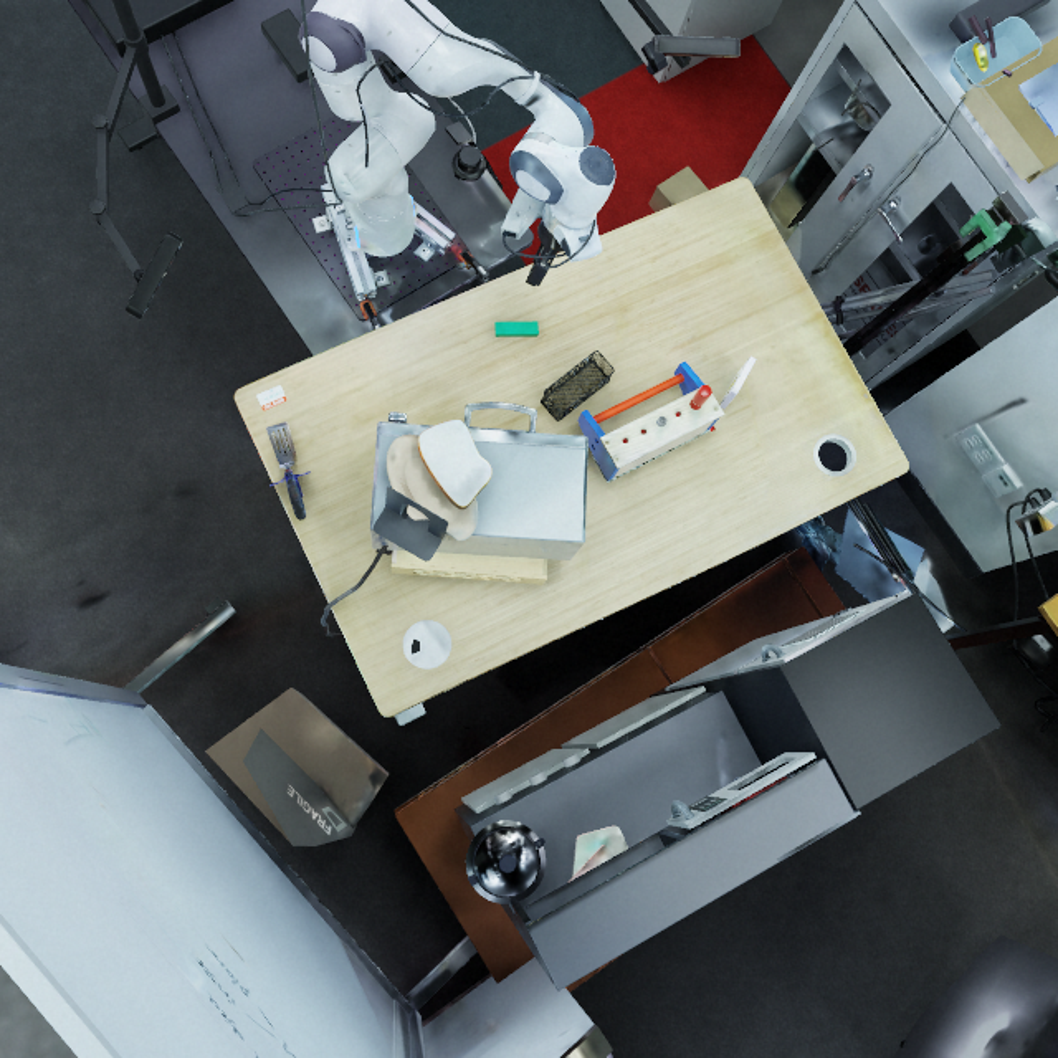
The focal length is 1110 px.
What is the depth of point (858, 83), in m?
2.689
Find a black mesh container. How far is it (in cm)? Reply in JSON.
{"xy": [546, 405], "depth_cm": 228.1}
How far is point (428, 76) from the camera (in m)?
1.809
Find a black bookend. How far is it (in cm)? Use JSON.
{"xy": [419, 536], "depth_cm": 195.1}
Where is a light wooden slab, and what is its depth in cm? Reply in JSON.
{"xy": [475, 572], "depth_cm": 213.5}
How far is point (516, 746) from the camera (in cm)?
290.8
